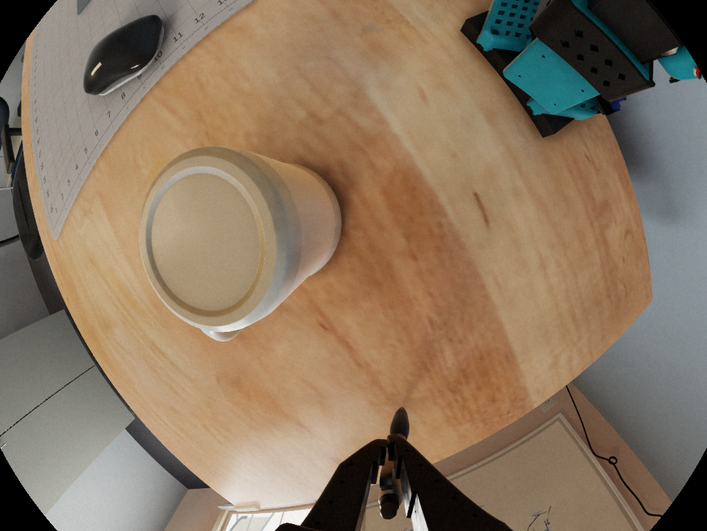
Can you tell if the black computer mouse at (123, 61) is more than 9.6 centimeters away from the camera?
Yes.

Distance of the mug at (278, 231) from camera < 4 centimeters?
No.

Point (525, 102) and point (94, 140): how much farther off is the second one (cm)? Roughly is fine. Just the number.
3

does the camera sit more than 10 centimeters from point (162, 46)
Yes.

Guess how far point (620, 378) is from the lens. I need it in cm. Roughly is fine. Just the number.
40

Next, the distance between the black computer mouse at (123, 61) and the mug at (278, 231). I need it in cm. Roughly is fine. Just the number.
25

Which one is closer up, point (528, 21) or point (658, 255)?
point (528, 21)

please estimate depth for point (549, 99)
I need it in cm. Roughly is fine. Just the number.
10

